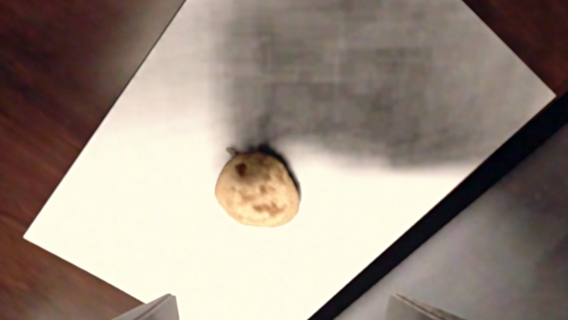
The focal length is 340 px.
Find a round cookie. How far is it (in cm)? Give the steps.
Location: (246, 198)
Edges: (214, 189), (297, 189)
Size in the image = 297 - 214 = 83 px
True size ≈ 3.8 cm
Distance = focal length × true size / size in the image = 340 × 3.8 / 83 = 15.6 cm
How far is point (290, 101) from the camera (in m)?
0.148
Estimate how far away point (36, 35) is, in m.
0.140
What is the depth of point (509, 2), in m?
0.137
